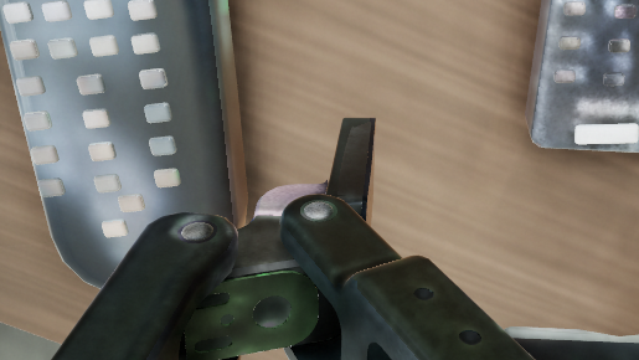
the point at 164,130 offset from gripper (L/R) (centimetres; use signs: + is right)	-9.0
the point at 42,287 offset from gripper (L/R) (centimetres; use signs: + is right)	-14.3
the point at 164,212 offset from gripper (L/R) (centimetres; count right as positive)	-9.2
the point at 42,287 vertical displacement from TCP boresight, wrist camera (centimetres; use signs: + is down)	7.1
